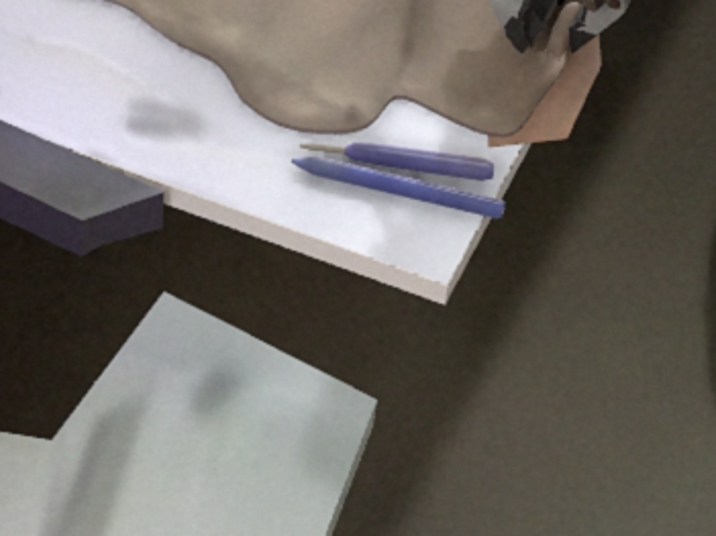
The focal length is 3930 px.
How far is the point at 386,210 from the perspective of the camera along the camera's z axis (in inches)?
74.47

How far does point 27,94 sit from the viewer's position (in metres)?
1.917

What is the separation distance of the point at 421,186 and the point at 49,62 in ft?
0.644

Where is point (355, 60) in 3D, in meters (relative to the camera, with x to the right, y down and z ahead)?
(-0.001, -0.102, 1.937)

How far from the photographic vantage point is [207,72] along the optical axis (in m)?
1.933

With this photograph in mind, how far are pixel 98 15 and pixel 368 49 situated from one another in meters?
0.135

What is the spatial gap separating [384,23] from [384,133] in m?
0.065

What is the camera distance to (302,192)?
189.4cm

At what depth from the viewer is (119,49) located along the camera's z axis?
6.355 ft

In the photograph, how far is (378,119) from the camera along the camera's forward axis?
192.3cm

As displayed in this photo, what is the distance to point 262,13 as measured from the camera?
76.70 inches

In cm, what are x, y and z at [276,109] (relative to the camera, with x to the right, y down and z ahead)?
(-4.0, -7.8, 191.7)

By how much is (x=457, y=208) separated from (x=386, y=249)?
0.041m

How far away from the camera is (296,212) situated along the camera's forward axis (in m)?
1.887
